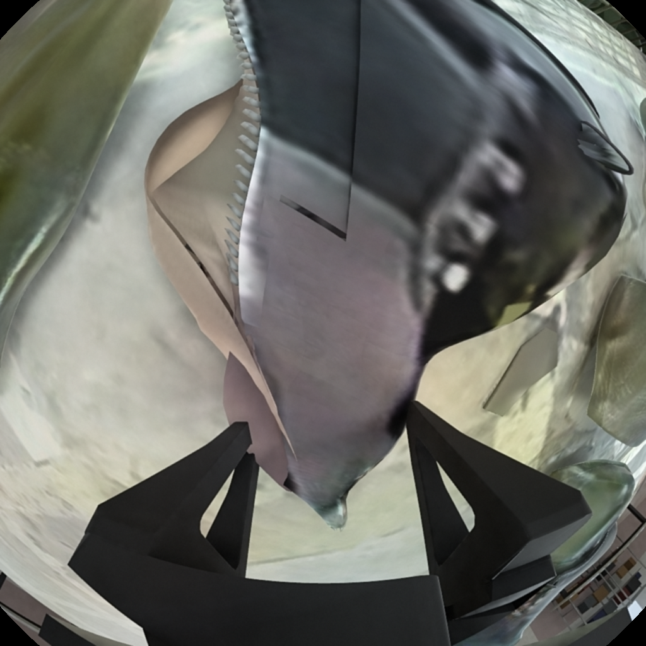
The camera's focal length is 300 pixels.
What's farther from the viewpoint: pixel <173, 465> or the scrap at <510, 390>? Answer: the scrap at <510, 390>
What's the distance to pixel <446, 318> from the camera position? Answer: 9.8cm
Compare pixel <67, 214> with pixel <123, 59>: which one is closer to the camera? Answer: pixel <123, 59>
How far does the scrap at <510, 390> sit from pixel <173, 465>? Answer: 18.2cm
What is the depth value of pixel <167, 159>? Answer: 8.1cm
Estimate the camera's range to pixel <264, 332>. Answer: 8.8cm
